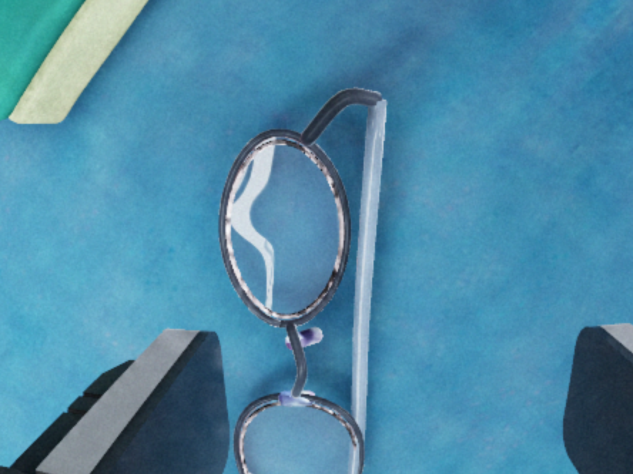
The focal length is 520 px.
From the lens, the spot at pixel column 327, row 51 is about 12 cm away.
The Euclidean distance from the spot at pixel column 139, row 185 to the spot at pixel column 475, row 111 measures 9 cm.
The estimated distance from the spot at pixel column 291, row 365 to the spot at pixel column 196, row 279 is 3 cm.
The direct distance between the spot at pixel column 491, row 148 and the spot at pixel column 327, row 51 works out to 5 cm.
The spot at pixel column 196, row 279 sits 14 cm from the camera.
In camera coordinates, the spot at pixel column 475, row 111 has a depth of 12 cm.
